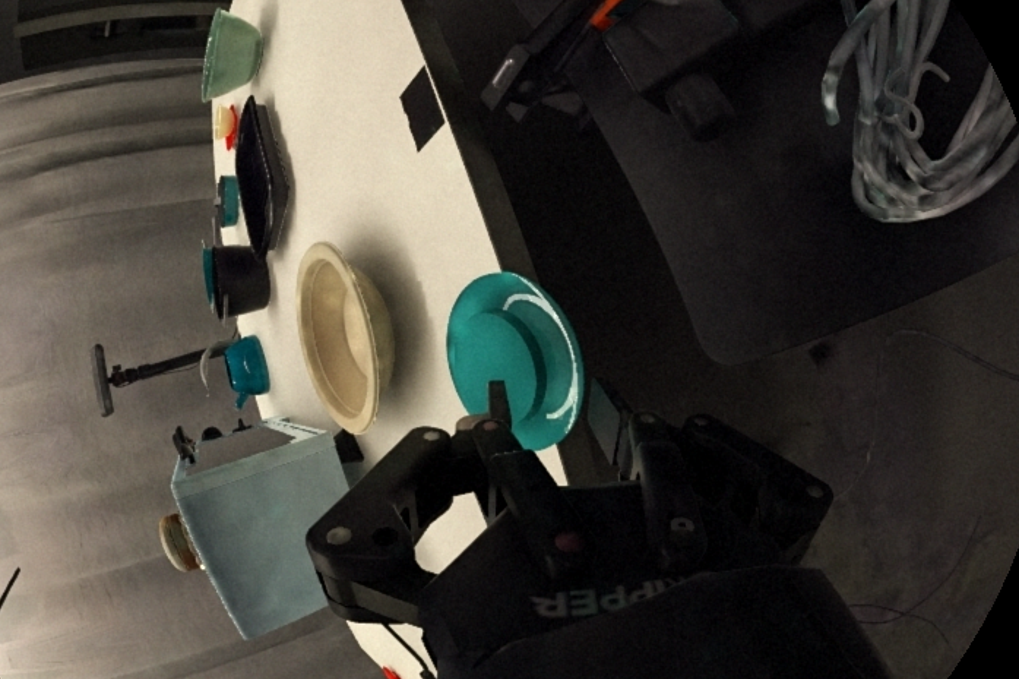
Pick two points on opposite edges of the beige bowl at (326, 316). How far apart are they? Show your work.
Real size ≈ 14.4 cm
Edge pixels: (330, 242), (362, 432)
Size in pixels = √((362 - 330)² + (432 - 242)²) = 193 px
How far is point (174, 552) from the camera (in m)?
0.315
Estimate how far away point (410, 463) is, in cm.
10.4
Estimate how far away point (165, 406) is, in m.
0.889
